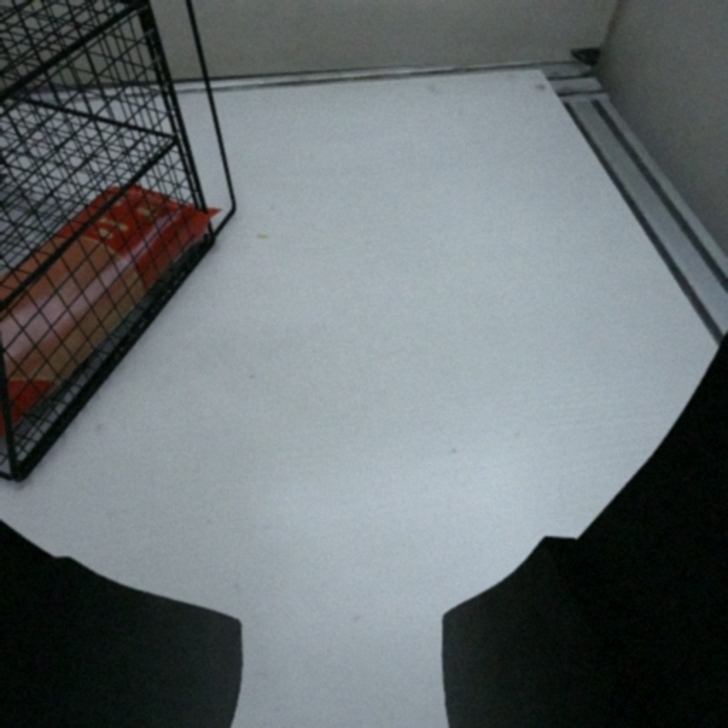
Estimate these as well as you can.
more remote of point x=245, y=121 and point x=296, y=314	point x=245, y=121
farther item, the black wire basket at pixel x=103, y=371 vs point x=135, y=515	the black wire basket at pixel x=103, y=371
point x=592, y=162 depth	18.1 inches
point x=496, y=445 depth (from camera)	12.1 inches
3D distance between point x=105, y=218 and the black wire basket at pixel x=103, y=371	4.1 inches
